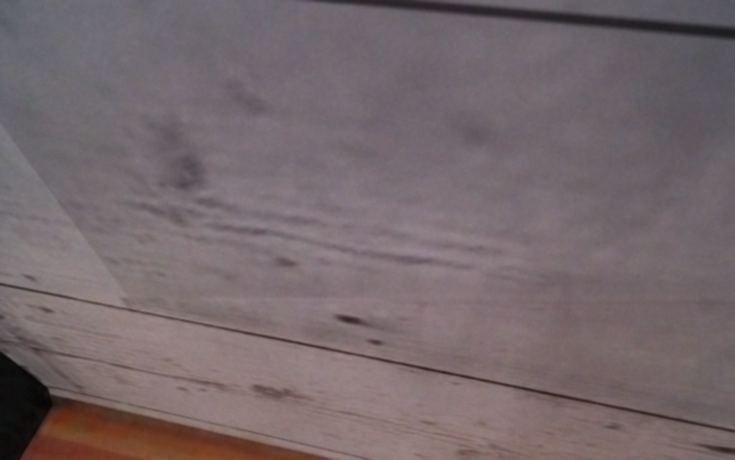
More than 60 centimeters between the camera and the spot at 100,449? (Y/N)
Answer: N
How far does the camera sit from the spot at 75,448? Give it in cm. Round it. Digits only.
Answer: 26
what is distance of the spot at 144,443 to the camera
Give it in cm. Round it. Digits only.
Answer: 26
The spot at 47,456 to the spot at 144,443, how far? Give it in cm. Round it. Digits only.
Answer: 5
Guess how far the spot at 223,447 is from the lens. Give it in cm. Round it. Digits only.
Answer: 25
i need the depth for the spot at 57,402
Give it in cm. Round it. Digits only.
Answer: 27
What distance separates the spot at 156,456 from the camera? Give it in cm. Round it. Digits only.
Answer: 25
